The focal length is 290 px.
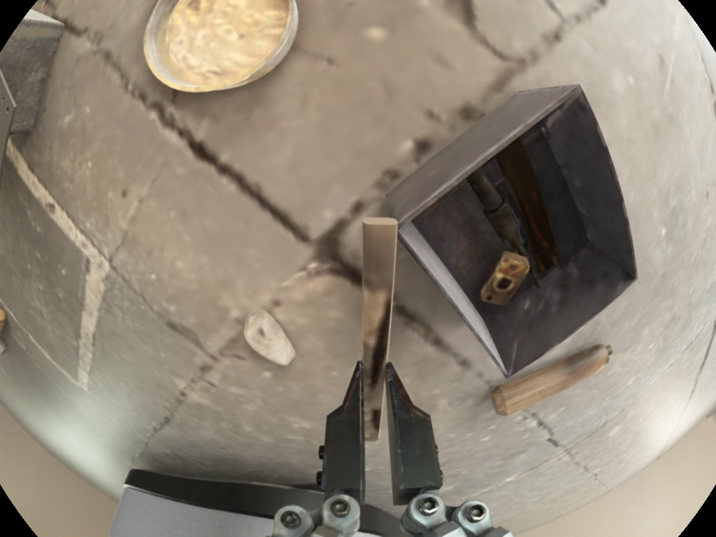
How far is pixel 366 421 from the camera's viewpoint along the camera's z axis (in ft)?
0.45

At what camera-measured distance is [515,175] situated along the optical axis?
14.0cm

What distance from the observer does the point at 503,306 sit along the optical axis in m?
0.20

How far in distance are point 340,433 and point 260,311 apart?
0.14 m

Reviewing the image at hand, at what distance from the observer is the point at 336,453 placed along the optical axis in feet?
0.24

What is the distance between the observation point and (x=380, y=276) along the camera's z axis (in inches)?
3.73

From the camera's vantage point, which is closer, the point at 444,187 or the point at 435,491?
the point at 435,491

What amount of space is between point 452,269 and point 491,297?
35 millimetres

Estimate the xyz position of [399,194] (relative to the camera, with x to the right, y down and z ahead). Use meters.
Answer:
(0.021, -0.037, 0.141)

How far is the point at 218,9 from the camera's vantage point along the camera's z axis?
9.9 centimetres

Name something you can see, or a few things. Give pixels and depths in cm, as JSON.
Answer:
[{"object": "beige stone", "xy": [267, 335], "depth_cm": 20.0}, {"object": "small rectangular block", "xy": [504, 287], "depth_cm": 17.5}, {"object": "dark brown bar", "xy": [547, 252], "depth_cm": 16.8}, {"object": "long thin bar", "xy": [374, 352], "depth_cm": 11.1}, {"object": "worn wooden handle", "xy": [521, 396], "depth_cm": 22.4}]

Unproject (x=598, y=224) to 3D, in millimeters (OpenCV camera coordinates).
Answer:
(159, -29, 143)

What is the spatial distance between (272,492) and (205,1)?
0.47 metres

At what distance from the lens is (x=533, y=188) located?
0.475 feet

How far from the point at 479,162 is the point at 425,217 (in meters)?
0.07

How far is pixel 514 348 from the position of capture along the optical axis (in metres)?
0.17

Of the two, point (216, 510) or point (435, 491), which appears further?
point (216, 510)

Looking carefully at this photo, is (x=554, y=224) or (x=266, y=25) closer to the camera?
(x=266, y=25)
